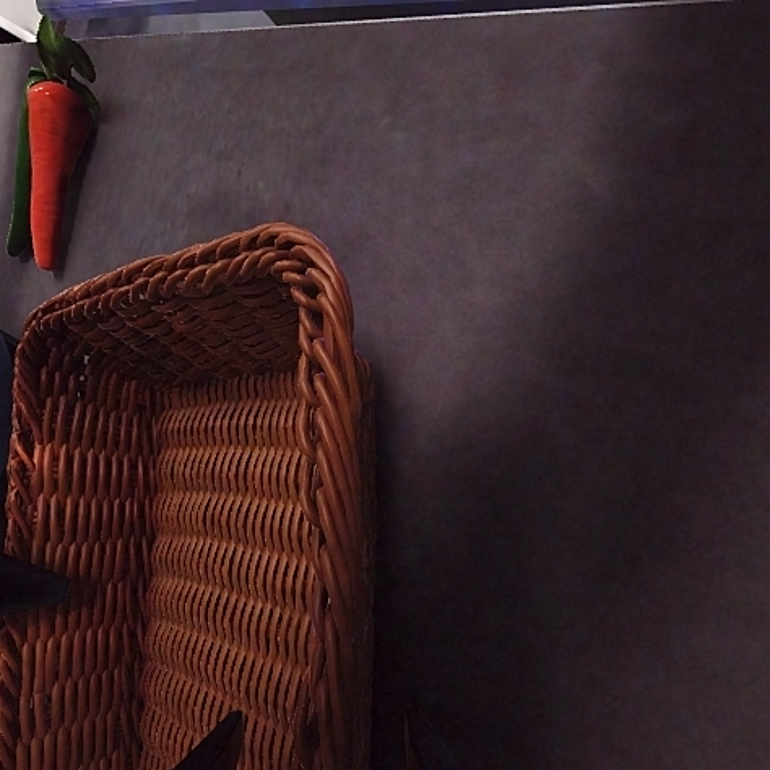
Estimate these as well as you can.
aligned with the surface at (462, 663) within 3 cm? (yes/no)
no

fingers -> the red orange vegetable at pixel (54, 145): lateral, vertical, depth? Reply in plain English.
The TCP reaches the red orange vegetable at pixel (54, 145) after a tool-frame translation of 22.6 cm to the left, 24.4 cm up and 23.2 cm forward.

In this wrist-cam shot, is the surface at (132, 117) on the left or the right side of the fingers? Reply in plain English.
The surface at (132, 117) is positioned to the gripper's left.

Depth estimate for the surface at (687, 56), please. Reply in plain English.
The estimated depth of the surface at (687, 56) from the camera is 11.8 cm.

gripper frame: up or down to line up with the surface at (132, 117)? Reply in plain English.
In the gripper frame, pointing straight at the surface at (132, 117) requires the gripper to move up.

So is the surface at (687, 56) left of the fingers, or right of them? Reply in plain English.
From the hand's current position, the surface at (687, 56) is to the right.

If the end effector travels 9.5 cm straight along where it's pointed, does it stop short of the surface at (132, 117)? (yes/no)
yes

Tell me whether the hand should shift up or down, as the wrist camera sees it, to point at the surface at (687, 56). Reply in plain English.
In the camera picture, the jaws need to travel toward the surface at (687, 56) by going up.

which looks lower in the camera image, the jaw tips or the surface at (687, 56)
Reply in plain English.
In the camera image, the jaw tips appear lower than the surface at (687, 56).

